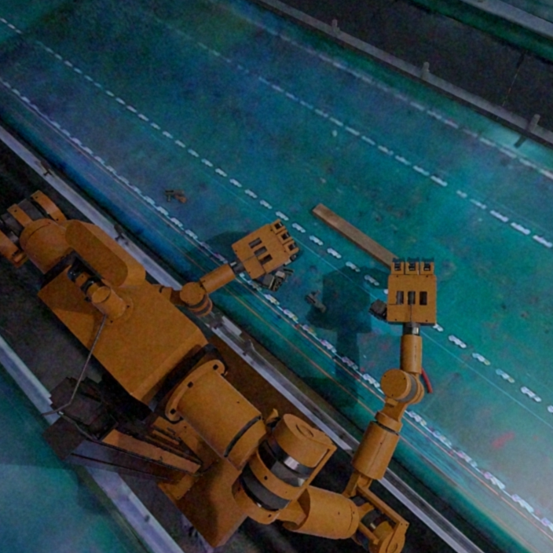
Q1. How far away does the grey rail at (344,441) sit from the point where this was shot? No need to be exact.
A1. approximately 1.2 m

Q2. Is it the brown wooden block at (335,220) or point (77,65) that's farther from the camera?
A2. point (77,65)

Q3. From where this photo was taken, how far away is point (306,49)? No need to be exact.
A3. approximately 2.0 m

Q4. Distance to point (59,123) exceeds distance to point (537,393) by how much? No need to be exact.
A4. approximately 0.6 m

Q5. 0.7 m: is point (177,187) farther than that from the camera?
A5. yes

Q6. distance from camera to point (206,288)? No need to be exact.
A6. approximately 1.3 m

